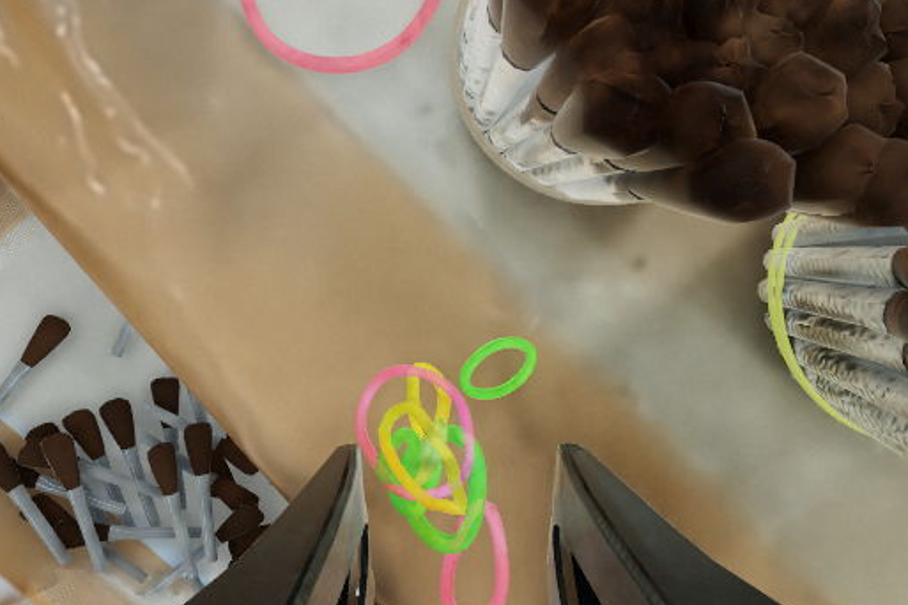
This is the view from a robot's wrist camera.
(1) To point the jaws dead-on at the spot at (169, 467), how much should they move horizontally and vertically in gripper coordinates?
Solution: 4.3 inches to the left; 4.3 inches down
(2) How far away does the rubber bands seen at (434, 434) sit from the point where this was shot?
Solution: 4.0 inches
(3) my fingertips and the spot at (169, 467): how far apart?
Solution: 7.7 inches
